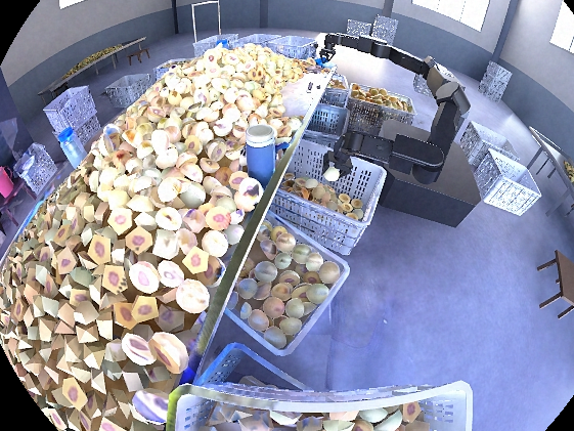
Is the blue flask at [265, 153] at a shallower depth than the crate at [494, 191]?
yes

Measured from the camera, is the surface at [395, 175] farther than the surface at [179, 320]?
yes

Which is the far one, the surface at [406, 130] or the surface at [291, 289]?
surface at [406, 130]

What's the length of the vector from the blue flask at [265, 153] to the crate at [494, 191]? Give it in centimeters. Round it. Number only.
160

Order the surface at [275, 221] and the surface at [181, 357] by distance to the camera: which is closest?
surface at [181, 357]

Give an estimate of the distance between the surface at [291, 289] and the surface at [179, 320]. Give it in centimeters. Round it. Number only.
35

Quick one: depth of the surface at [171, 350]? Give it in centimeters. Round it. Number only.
32

